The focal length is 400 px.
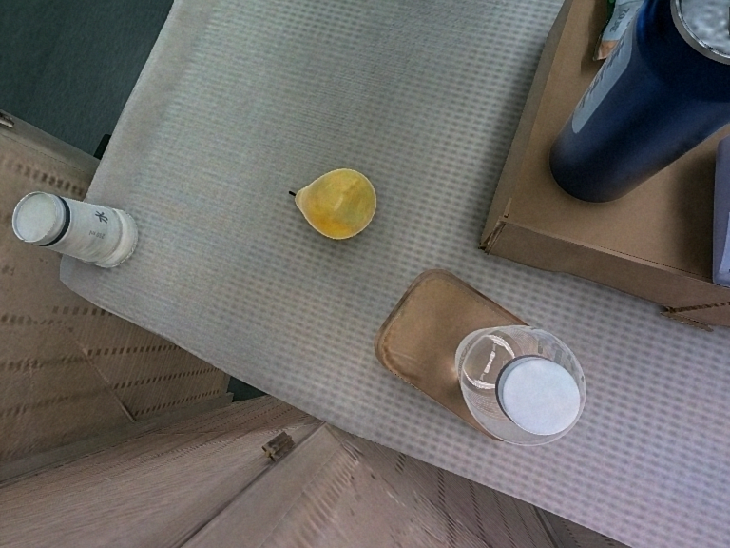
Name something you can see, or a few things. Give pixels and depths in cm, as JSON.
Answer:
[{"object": "yellow pear", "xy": [336, 192], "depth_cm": 38.7}]

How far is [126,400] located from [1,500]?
31.4cm

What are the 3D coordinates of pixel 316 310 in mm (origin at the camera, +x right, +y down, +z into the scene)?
(-55, 41, 447)

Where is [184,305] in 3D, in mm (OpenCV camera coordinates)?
(-213, 38, 475)

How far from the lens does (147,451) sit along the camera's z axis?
58.4 centimetres

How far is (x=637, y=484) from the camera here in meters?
0.373

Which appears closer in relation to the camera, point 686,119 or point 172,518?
point 686,119

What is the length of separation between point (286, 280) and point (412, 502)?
276mm

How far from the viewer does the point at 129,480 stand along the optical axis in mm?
387

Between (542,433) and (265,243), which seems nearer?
(542,433)

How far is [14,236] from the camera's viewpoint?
0.507m

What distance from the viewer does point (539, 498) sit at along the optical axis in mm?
385

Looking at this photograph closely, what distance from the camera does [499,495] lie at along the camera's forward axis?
77.4 centimetres

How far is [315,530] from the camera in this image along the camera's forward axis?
0.267 m

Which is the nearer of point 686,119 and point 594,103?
point 686,119

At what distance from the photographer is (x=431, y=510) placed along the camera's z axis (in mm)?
449

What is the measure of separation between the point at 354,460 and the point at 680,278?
1.058 ft

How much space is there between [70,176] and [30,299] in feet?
0.582
